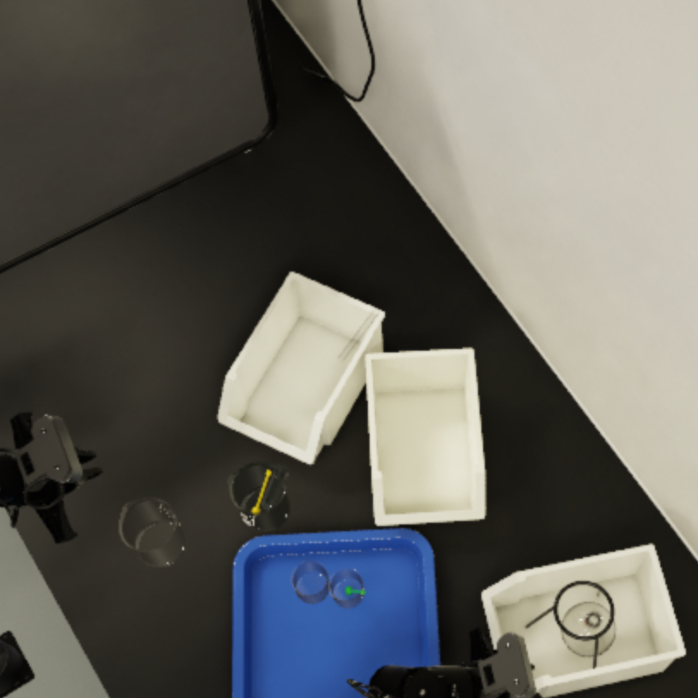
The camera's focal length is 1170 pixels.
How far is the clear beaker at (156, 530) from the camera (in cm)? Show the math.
Actual size ≈ 7.6 cm
Opposite edges: (125, 544), (177, 521)
Apparent size = √((177 − 125)² + (544 − 521)²) = 57 px
Distance from the camera = focal length × actual size ÷ apparent size = 1170 × 7.6 ÷ 57 = 156.0 cm
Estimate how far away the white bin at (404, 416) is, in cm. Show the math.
Actual size ≈ 24.9 cm
Opposite edges: (421, 350), (430, 522)
Apparent size = √((430 − 421)² + (522 − 350)²) = 172 px
Distance from the camera = focal length × actual size ÷ apparent size = 1170 × 24.9 ÷ 172 = 169.4 cm
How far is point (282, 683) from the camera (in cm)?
162.3
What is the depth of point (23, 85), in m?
1.55
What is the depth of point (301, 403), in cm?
178.5
